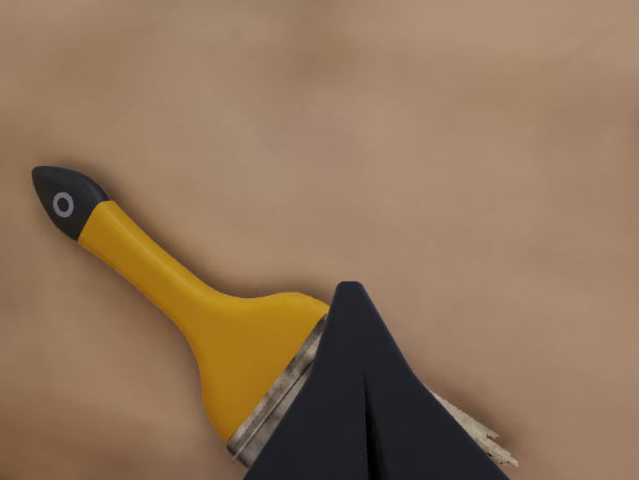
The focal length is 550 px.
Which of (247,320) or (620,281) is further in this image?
(247,320)

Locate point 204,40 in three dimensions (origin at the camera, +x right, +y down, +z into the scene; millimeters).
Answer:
(-44, -75, 206)

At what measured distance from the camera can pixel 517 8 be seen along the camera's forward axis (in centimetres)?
17.4

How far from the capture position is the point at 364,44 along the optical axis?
0.19 metres

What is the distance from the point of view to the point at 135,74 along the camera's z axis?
8.52 inches

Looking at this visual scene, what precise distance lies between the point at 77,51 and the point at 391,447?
8.52 inches

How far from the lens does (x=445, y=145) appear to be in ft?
0.61

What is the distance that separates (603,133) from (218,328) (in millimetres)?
150

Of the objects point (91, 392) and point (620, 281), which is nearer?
point (620, 281)

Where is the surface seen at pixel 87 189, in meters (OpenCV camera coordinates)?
(-0.094, -0.020, 0.220)

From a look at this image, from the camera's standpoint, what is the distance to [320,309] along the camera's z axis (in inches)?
7.76

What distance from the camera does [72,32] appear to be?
0.22 metres

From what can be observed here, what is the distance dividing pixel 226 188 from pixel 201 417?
0.330 ft

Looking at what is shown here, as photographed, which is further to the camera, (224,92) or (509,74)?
(224,92)

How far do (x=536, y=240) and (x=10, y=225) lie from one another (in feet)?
0.73

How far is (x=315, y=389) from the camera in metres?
0.07

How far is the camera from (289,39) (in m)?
0.20

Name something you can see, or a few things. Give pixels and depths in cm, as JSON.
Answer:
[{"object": "paint brush", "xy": [238, 335], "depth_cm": 20.6}]
